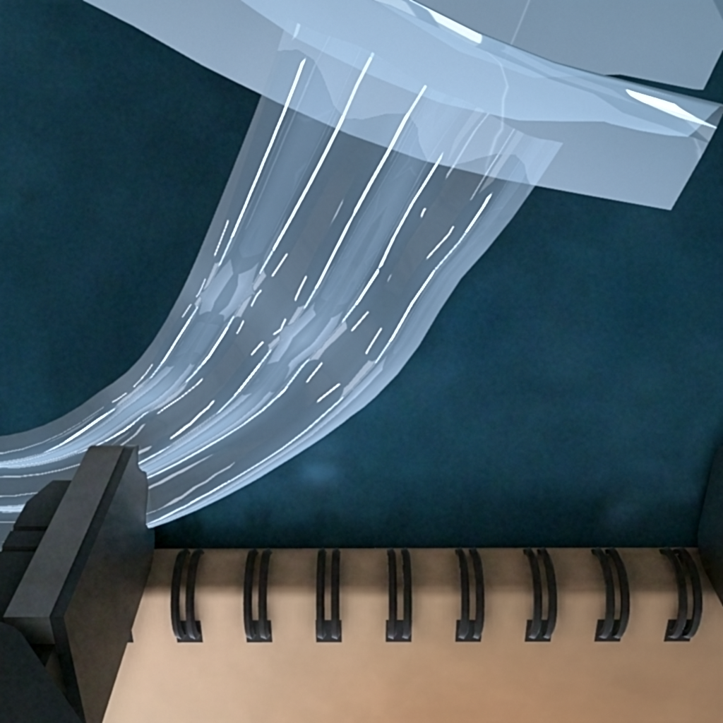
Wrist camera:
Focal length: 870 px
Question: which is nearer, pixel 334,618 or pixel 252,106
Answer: Pixel 252,106.

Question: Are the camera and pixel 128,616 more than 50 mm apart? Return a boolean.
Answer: True

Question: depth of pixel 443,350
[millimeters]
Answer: Approx. 124 mm.

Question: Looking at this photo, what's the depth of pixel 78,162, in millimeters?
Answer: Approx. 112 mm.

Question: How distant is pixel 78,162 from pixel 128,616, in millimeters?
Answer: Approx. 62 mm.

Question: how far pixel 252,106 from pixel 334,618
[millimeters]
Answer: Approx. 73 mm.

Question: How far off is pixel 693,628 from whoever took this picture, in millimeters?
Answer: Approx. 130 mm.

